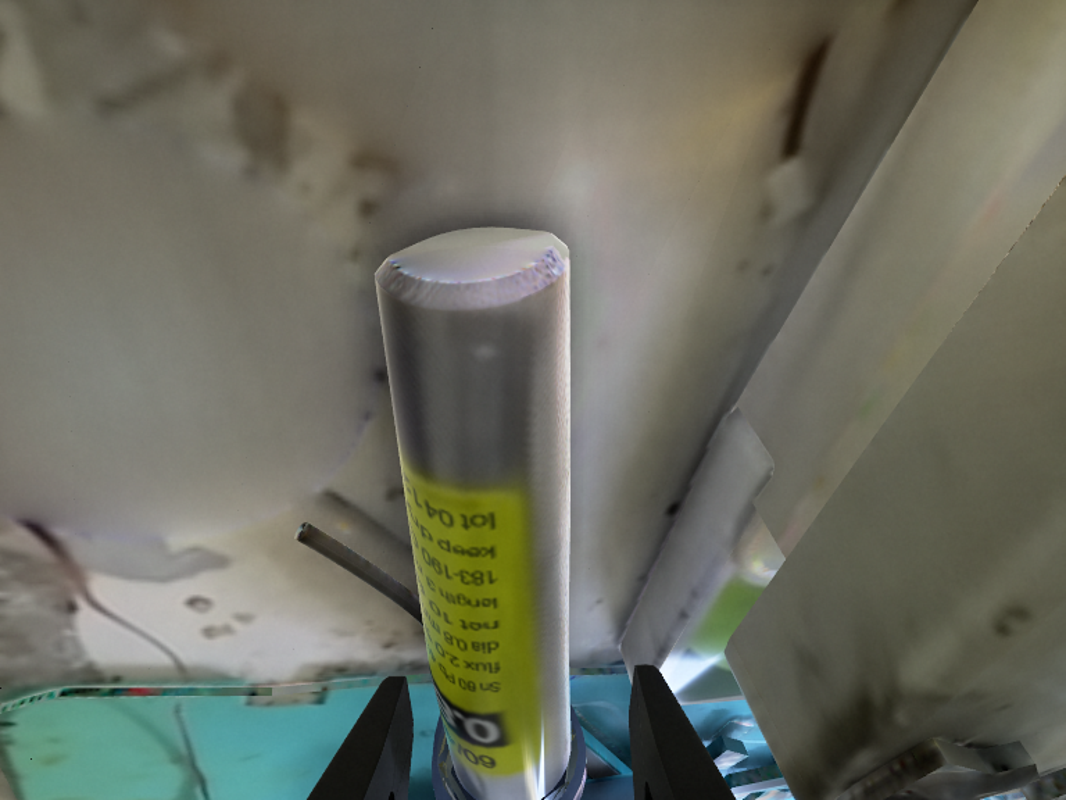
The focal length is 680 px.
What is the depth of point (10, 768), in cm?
11.2
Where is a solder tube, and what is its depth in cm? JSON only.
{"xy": [475, 584], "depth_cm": 7.4}
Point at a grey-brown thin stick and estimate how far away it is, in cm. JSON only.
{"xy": [385, 582], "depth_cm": 9.4}
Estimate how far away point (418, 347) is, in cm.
6.1
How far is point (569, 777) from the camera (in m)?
0.11
